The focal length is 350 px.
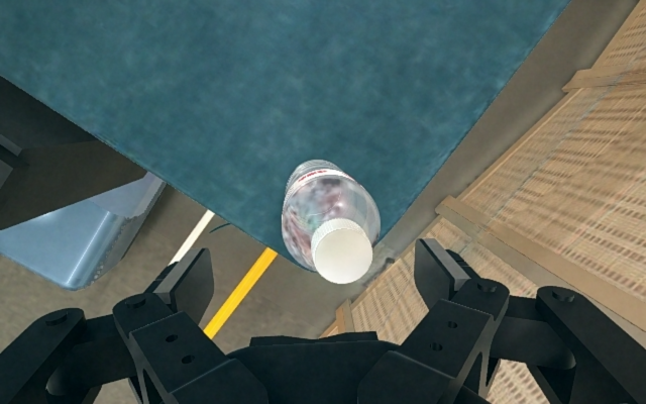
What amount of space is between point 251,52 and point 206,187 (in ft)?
0.490

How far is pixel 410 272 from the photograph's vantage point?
1038 mm

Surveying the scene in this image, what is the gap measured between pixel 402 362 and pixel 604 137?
3.224ft

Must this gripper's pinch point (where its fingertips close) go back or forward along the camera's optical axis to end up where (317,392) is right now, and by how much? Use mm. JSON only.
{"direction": "back", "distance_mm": 84}

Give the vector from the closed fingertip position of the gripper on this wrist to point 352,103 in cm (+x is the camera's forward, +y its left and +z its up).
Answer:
(21.4, -3.5, 12.8)

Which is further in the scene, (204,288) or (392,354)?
(204,288)

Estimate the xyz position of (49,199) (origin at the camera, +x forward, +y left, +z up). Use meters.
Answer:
(0.497, 0.389, 0.004)

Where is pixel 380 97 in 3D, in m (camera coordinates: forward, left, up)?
(0.365, -0.060, 0.109)

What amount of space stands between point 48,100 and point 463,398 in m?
0.445

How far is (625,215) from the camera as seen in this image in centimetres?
61.7

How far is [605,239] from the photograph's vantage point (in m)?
0.614

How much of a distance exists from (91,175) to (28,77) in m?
0.238

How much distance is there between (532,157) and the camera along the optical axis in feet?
3.149

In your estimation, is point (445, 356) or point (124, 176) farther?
point (124, 176)

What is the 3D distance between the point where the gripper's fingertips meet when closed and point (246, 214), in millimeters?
253

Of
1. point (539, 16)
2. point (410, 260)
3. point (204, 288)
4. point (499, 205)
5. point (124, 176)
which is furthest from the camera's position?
point (410, 260)

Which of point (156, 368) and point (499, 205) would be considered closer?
point (156, 368)

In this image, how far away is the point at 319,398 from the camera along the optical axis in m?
0.067

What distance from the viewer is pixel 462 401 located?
0.065 meters

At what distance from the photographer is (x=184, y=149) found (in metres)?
0.372

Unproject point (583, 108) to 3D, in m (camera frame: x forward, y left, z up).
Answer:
(0.937, -0.701, 0.251)

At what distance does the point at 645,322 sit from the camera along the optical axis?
476 millimetres

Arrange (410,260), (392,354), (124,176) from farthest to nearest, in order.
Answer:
(410,260) → (124,176) → (392,354)

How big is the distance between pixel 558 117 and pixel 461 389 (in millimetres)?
1168

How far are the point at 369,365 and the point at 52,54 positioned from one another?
429mm

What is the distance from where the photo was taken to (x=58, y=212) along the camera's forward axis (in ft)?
2.722

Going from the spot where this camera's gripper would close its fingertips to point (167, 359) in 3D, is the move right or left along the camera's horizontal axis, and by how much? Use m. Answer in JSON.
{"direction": "left", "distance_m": 0.027}
